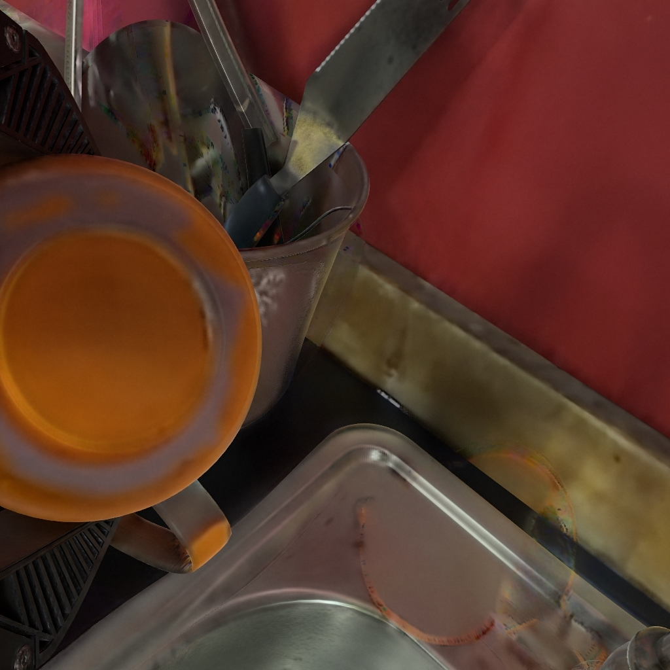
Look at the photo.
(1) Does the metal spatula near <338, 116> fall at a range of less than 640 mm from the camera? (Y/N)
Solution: Y
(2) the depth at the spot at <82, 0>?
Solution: As far as I can tell, the spot at <82, 0> is 341 mm from the camera.
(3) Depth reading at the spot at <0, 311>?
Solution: Along the camera's viewing axis, the spot at <0, 311> is 138 mm out.
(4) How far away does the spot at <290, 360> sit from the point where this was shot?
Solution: As far as I can tell, the spot at <290, 360> is 372 mm from the camera.
